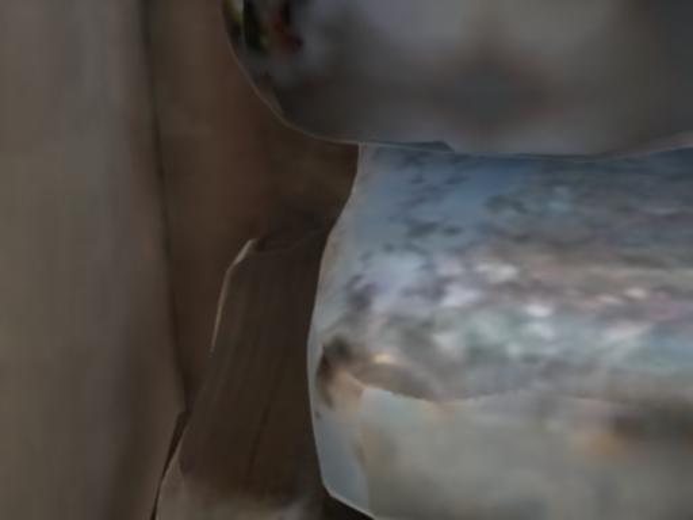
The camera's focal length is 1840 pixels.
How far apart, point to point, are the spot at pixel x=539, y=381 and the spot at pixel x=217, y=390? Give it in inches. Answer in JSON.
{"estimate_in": 4.7}
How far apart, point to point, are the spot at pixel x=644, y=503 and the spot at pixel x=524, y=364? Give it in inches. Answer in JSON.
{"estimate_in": 1.4}
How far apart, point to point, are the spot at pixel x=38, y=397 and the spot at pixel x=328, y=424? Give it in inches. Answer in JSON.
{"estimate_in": 2.6}
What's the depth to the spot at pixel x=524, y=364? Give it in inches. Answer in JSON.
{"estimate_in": 14.2}
